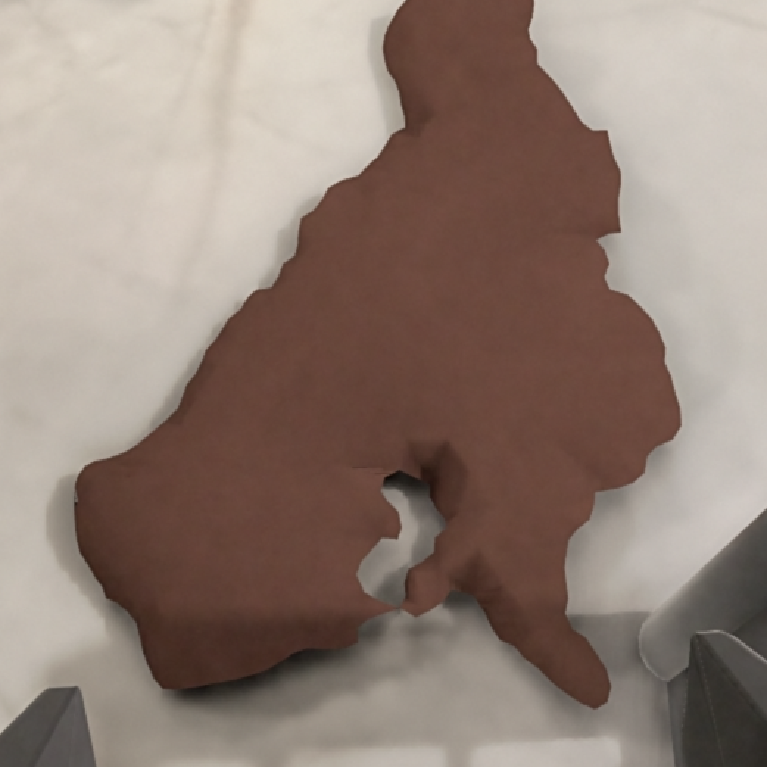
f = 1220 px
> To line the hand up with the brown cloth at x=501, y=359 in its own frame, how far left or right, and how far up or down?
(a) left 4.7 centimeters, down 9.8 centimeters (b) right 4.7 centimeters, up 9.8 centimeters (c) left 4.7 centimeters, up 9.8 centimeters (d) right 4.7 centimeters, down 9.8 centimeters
(d) right 4.7 centimeters, down 9.8 centimeters
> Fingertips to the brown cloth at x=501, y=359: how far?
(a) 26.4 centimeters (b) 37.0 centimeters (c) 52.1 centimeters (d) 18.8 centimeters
(a) 26.4 centimeters
